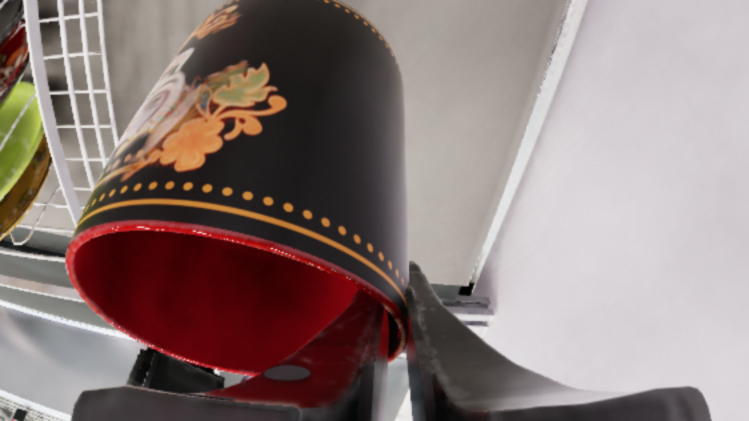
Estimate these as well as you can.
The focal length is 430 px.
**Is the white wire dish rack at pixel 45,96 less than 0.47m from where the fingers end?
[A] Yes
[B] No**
A

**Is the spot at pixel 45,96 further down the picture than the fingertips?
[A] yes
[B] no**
B

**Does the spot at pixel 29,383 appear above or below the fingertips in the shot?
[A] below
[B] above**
A

